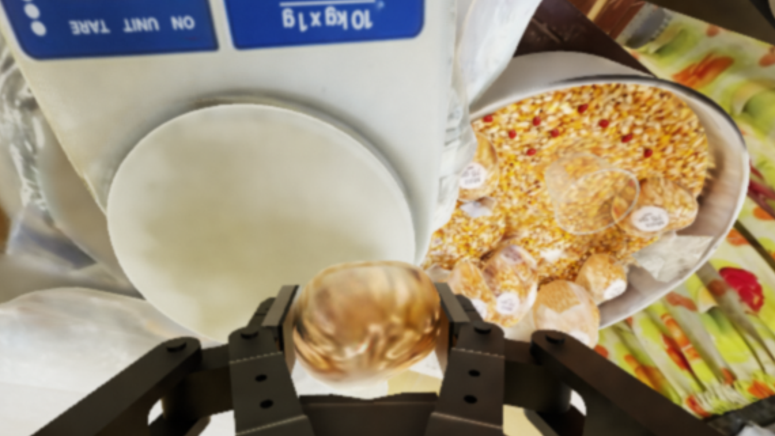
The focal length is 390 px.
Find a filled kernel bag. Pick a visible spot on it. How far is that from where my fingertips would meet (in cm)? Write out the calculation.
Where the fingertips would meet: at (365, 310), depth ≈ 15.4 cm
Filled kernel bag: at (363, 307), depth ≈ 11.7 cm
Ahead = object depth − fingertip depth = 11.7 − 15.4 = -3.7 cm
Right of the fingertips ≈ 0.0 cm
Down from the fingertips ≈ -0.7 cm
Distance = √(ahead² + right² + down²) = √((-3.7)² + 0.0² + (-0.7)²) = 3.8 cm
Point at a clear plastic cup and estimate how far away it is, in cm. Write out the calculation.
Position in the image: (575, 216)
Edge pixels: (583, 152), (604, 229)
Size in the image = √((604 − 583)² + (229 − 152)²) = 80 px
Physical size ≈ 8.2 cm
Distance = focal length × physical size ÷ size in the image = 390 × 8.2 ÷ 80 = 40.0 cm
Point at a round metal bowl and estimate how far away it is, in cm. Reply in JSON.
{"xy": [549, 76], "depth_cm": 31.5}
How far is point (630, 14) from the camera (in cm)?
89.6
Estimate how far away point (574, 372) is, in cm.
9.2
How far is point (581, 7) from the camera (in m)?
1.025
